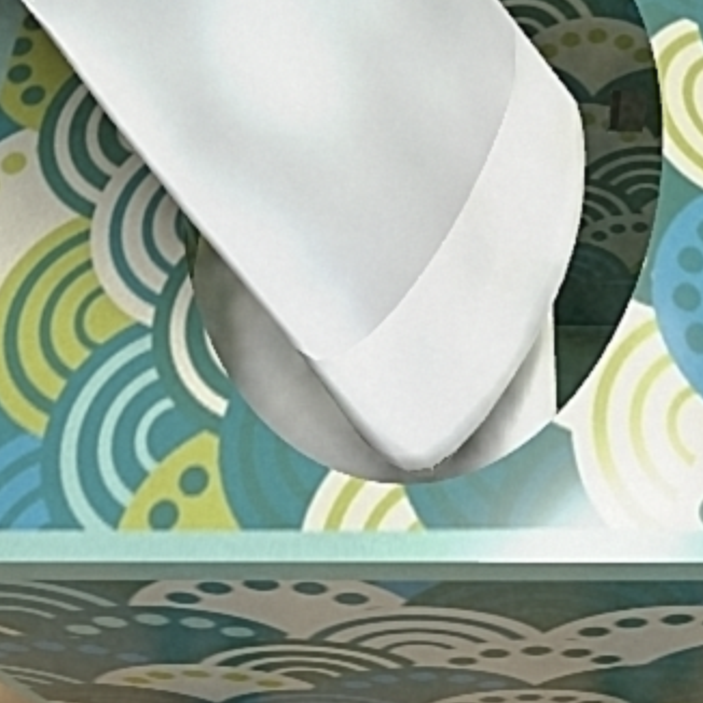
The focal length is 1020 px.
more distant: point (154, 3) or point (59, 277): Point (59, 277).
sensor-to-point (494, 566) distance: 9.4 cm.
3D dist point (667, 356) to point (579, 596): 2.6 cm.
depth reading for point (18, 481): 10.4 cm.
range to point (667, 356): 10.0 cm.
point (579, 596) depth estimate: 9.9 cm.
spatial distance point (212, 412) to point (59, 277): 2.5 cm.
